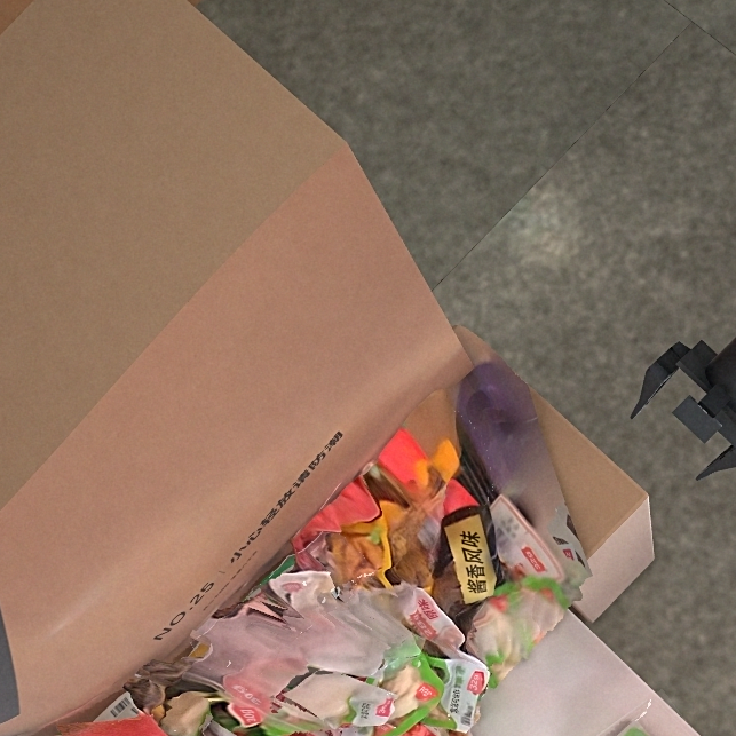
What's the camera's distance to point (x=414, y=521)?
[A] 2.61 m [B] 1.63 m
[B] 1.63 m

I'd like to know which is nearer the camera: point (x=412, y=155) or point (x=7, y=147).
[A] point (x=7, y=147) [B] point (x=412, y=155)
[A] point (x=7, y=147)

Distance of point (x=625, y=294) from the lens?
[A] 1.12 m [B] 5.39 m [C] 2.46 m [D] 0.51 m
[C] 2.46 m

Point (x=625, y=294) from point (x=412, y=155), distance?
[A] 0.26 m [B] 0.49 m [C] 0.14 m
[B] 0.49 m

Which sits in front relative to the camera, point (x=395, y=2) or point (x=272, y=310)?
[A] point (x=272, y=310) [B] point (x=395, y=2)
[A] point (x=272, y=310)

